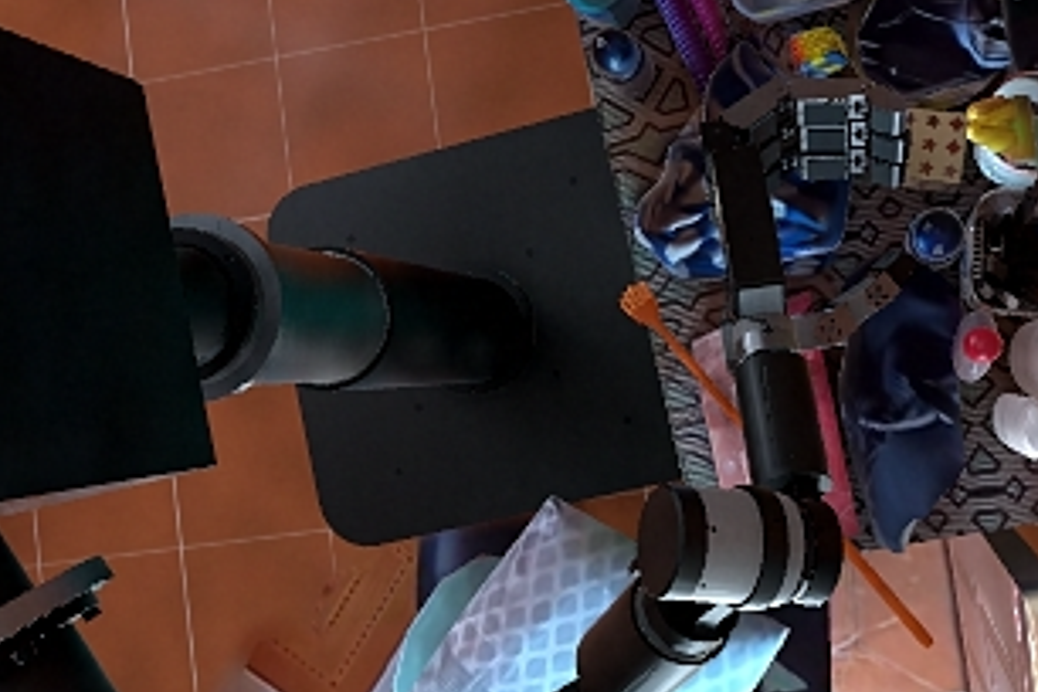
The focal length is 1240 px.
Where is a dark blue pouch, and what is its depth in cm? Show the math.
Location: (910, 334)
Edge pixels: (841, 407), (959, 407)
Apparent span = 959 - 841 = 118 px
Physical span ≈ 9.4 cm
Distance from the camera = focal length × physical span / apparent span = 1240 × 9.4 / 118 = 98.8 cm
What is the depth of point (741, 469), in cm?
101.8
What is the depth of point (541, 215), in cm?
185.5
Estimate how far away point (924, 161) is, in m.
0.984
